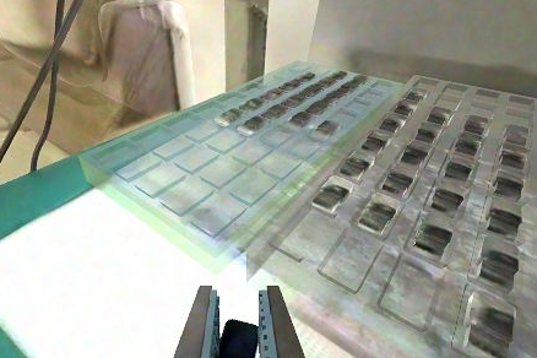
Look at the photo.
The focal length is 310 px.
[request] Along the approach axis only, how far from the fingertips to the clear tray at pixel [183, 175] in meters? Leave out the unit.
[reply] 0.114
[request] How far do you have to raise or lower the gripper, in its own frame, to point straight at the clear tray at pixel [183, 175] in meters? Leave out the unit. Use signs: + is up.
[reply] +0.030
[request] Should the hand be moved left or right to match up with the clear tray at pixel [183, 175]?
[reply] left
